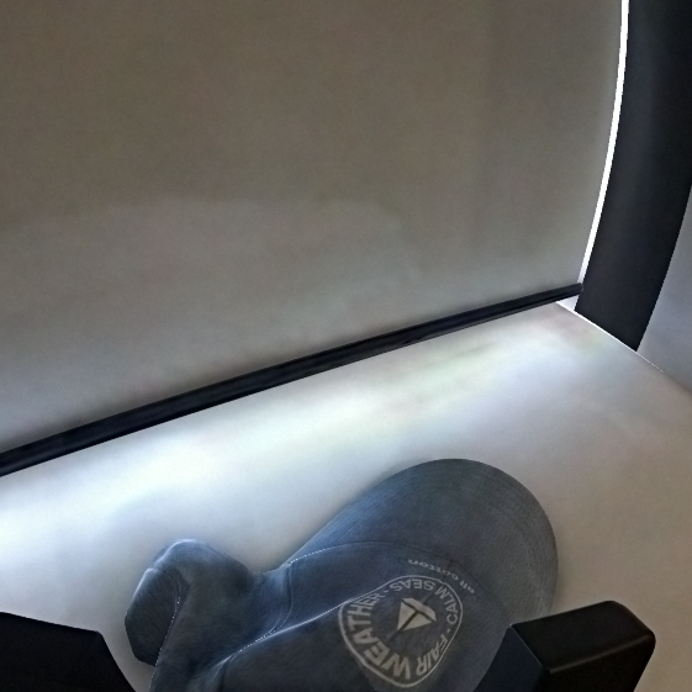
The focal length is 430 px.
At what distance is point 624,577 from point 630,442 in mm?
154

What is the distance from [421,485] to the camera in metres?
0.25

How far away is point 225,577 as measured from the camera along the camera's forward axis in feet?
0.65

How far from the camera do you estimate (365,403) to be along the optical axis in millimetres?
360

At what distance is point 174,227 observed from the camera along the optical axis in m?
0.23

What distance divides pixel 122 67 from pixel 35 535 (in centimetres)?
29.3

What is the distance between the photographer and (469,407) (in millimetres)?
365

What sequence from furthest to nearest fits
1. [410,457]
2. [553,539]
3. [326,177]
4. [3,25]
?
1. [410,457]
2. [326,177]
3. [553,539]
4. [3,25]

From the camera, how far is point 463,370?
0.41 m

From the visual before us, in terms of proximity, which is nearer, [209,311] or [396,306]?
[209,311]

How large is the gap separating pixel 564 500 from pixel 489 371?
161 millimetres

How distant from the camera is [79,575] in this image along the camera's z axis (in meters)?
0.20

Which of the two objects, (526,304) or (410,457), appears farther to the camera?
(526,304)

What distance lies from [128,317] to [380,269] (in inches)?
7.36

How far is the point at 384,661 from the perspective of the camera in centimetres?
12.7

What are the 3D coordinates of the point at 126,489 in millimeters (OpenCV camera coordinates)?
(-155, 99, 263)

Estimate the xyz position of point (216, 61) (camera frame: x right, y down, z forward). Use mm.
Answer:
(-66, -157, 192)

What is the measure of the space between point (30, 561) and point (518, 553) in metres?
0.30

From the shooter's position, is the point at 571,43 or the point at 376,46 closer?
the point at 376,46

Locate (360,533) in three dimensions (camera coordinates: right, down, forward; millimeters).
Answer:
(9, 103, 222)

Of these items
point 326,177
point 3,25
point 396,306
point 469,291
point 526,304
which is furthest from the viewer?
point 526,304

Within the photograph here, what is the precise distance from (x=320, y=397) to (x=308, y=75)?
9.83 inches

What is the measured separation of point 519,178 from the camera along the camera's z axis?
1.198 feet
